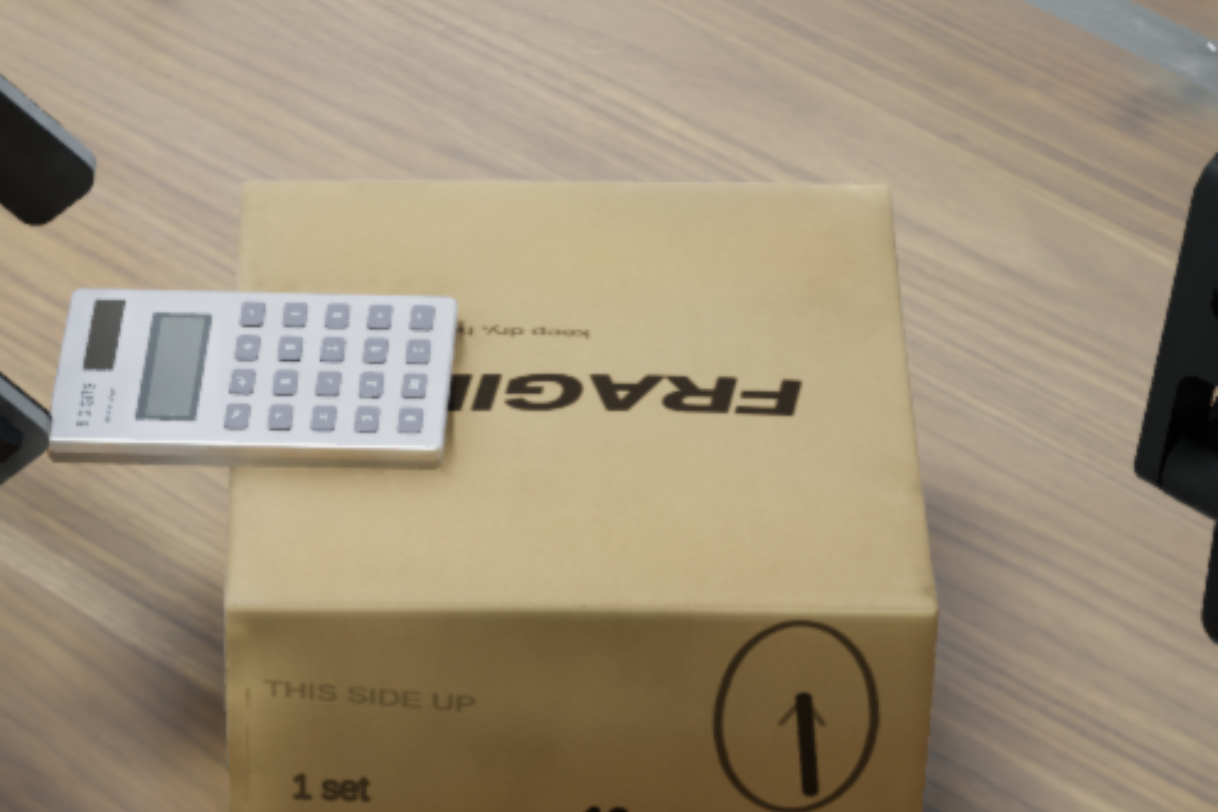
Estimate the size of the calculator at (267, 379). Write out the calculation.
Physical span ≈ 8.6 cm
Endpoints: (57, 375), (450, 384)
Span in pixels = sqrt((450 - 57)^2 + (384 - 375)^2) = 393 px
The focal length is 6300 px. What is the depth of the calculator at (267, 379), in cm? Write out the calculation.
Distance from the camera = focal length * physical span / span in pixels = 6300 * 8.6 / 393 = 137.9 cm
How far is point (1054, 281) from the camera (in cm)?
156.9
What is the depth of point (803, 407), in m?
1.383
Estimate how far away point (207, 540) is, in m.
1.481
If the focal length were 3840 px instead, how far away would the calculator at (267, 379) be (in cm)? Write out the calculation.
Distance from the camera = focal length * physical span / span in pixels = 3840 * 8.6 / 393 = 84.0 cm
